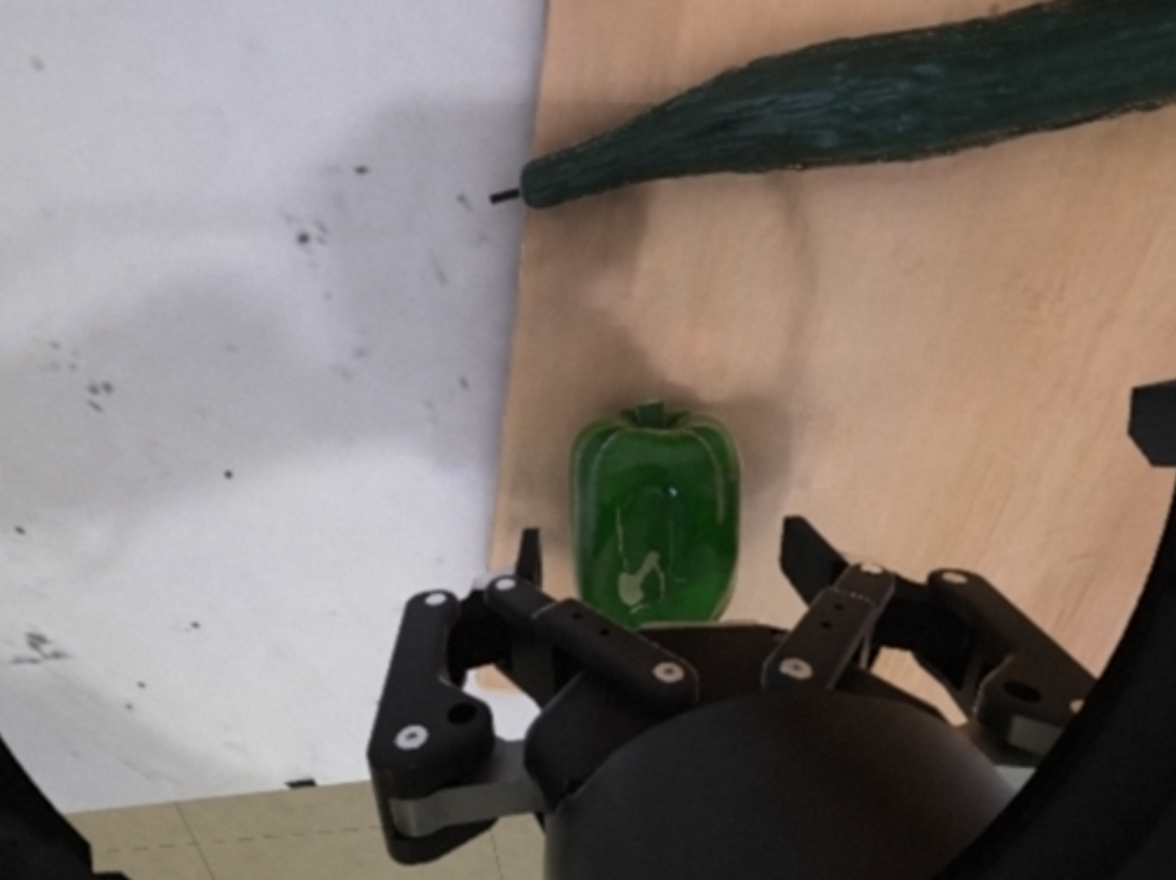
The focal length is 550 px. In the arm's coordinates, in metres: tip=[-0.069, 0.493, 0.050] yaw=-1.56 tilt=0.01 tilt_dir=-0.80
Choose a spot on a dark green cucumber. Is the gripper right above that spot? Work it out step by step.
Dark green cucumber: at (1002, 94)
Where the gripper would land: (641, 493)
Gap right in the image ≈ 0.102 m
Gap up in the image ≈ 0.137 m
Image right, in the arm's axes = (cos(yaw), sin(yaw)) = (cos(-1.56), sin(-1.56)) = (0.011, -1.000)
Image up, in the arm's axes = (-sin(yaw), cos(yaw)) = (1.000, 0.011)
Move = gap right * image right + gap up * image up = 0.102 * (0.011, -1.000) + 0.137 * (1.000, 0.011) = (0.138, -0.100) m
Target = tip + move = (-0.069, 0.493) + (0.138, -0.100) = (0.069, 0.393) m
Distance to move = sqrt(0.138^2 + (-0.100)^2) = 0.170 m
Lined up (within 0.02 m)? 0.170 >= 0.02, so no
